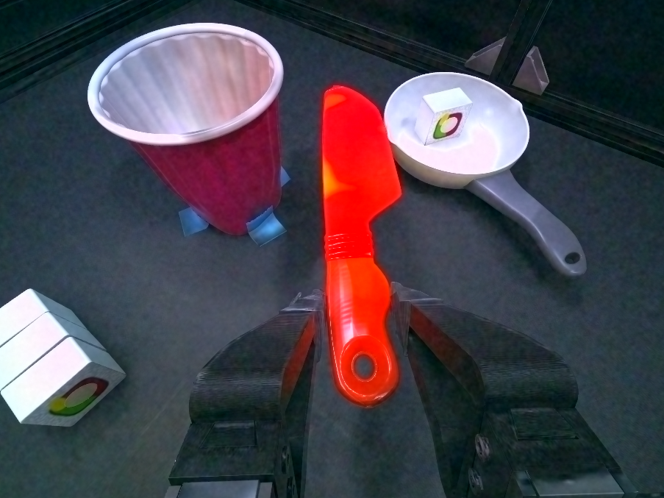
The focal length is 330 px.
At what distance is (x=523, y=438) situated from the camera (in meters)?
0.064

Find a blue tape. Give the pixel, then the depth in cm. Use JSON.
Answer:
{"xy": [270, 226], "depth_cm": 26.2}

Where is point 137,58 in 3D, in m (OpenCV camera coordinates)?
(-0.113, -0.110, 0.198)

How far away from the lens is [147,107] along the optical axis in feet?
0.695

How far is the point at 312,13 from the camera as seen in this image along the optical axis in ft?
1.299

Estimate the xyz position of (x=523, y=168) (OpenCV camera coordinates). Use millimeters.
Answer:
(168, -71, 295)

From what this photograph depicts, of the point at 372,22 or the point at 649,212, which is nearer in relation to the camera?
the point at 649,212

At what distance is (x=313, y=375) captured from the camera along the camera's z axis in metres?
0.119

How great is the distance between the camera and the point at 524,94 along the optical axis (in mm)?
320

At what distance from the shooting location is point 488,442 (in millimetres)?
67

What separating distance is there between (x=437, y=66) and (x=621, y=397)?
324mm

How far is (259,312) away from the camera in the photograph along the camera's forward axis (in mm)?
227

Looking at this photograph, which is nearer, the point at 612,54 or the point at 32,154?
the point at 612,54

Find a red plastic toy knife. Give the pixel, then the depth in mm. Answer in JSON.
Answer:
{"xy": [351, 329], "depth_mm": 134}

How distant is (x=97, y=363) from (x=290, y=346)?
15.2 cm

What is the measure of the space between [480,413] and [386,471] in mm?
139

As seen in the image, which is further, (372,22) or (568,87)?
(372,22)

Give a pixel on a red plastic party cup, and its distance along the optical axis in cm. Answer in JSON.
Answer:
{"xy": [179, 106], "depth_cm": 23.1}

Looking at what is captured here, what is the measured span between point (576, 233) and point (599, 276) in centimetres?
3.7

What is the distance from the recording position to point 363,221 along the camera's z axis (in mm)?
166

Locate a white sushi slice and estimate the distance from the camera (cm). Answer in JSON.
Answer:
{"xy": [74, 392], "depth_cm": 17.7}
